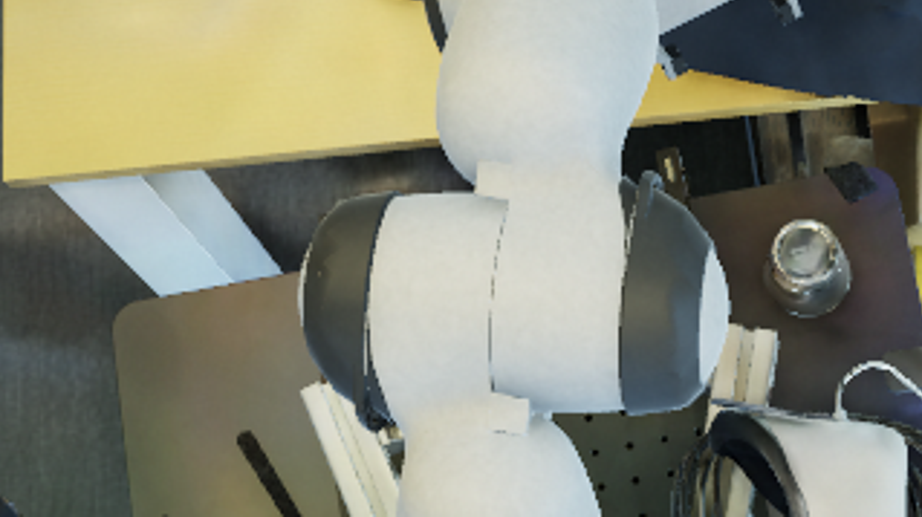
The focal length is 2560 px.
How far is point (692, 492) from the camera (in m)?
1.84
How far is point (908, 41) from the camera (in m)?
1.93
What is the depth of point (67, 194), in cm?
209.9
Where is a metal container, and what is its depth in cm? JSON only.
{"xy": [799, 267], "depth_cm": 182.7}
